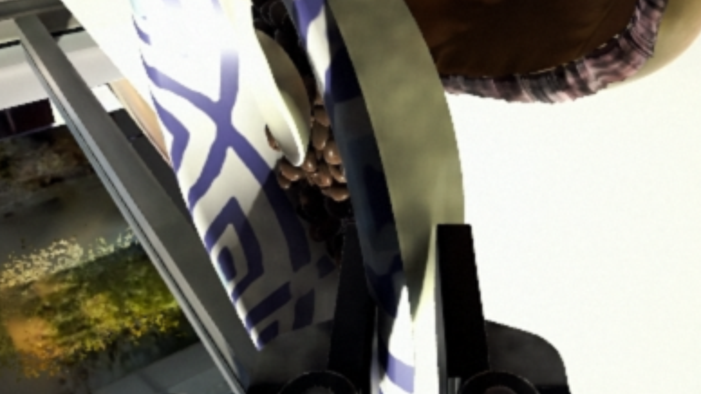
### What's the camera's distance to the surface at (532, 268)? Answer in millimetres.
347

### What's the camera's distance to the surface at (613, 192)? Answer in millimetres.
280

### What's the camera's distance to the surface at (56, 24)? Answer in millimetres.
1608

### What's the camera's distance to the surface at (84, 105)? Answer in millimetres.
1240

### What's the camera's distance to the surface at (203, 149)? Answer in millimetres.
230

